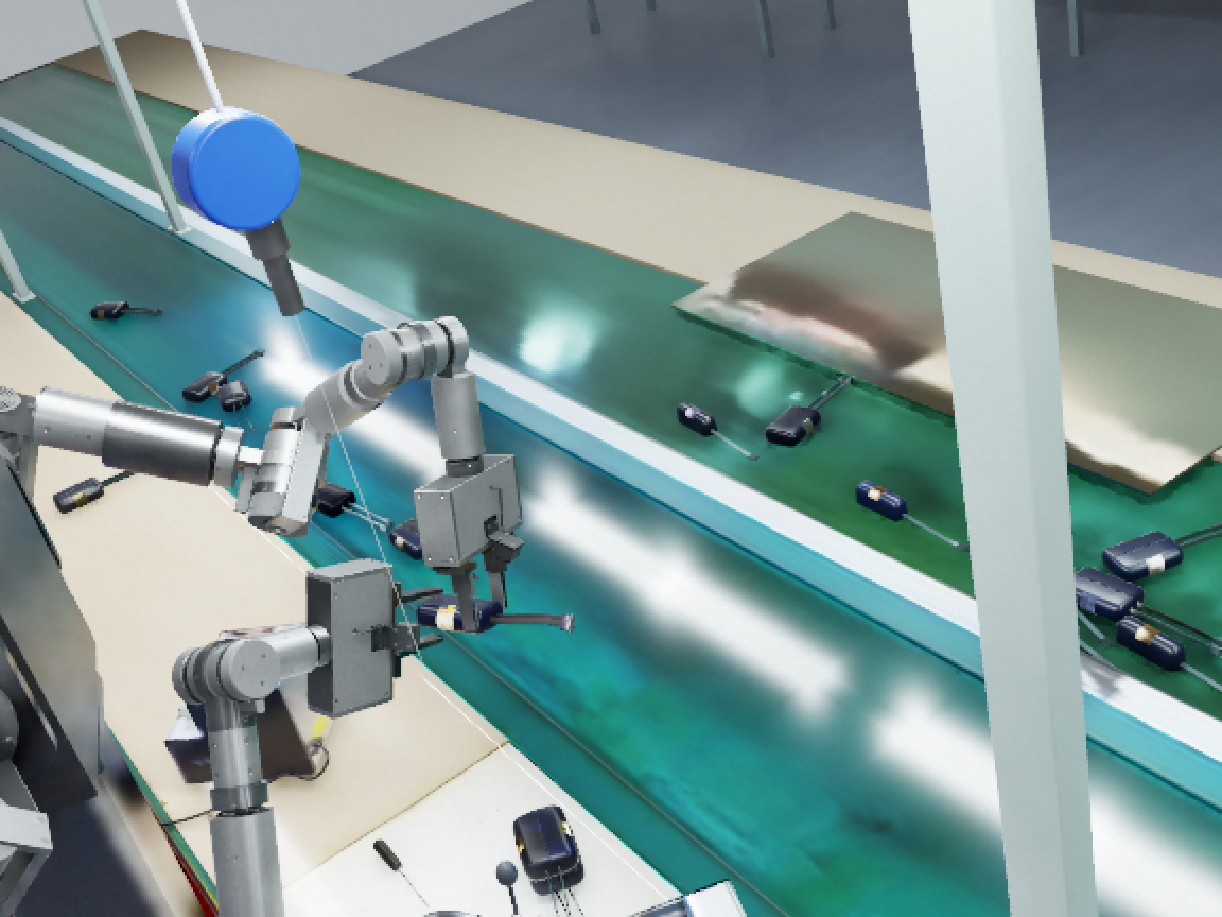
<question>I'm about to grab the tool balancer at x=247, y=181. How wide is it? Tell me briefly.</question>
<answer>Approximately 2.8 in.</answer>
